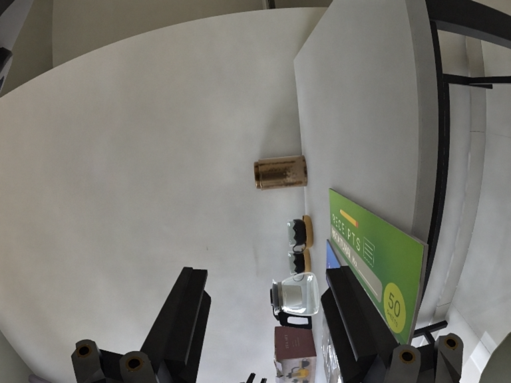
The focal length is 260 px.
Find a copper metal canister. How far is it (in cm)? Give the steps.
Location: (273, 169)
Endpoints: (259, 174), (307, 170)
Span in the image = sqrt((307 - 259)**2 + (174 - 170)**2) = 48 px
Actual span ~ 12.7 cm
Distance = focal length * actual span / span in the image = 260 * 12.7 / 48 = 68.8 cm
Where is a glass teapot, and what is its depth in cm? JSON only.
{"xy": [302, 304], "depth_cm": 60.4}
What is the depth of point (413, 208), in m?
0.161
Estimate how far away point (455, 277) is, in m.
0.875
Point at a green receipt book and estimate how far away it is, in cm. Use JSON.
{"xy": [377, 268], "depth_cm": 22.3}
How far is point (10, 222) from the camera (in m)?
0.890
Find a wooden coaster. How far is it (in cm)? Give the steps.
Location: (306, 217)
Endpoints: (306, 214), (310, 247)
Span in the image = sqrt((310 - 306)**2 + (247 - 214)**2) = 33 px
Actual span ~ 9.0 cm
Distance = focal length * actual span / span in the image = 260 * 9.0 / 33 = 70.9 cm
